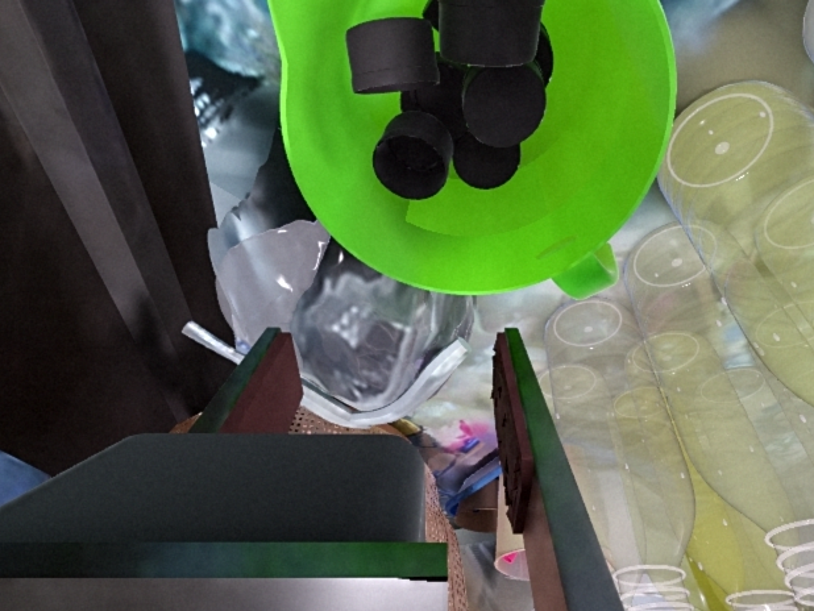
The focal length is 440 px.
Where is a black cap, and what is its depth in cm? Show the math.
Pixel: (422, 162)
Opposite edges: (395, 194), (434, 116)
Size in pixels = √((434 - 395)² + (194 - 116)²) = 87 px
True size ≈ 3.8 cm
Distance = focal length × true size / size in pixels = 440 × 3.8 / 87 = 19.2 cm
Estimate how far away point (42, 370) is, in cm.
45.1
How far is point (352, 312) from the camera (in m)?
0.21
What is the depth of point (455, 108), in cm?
20.5
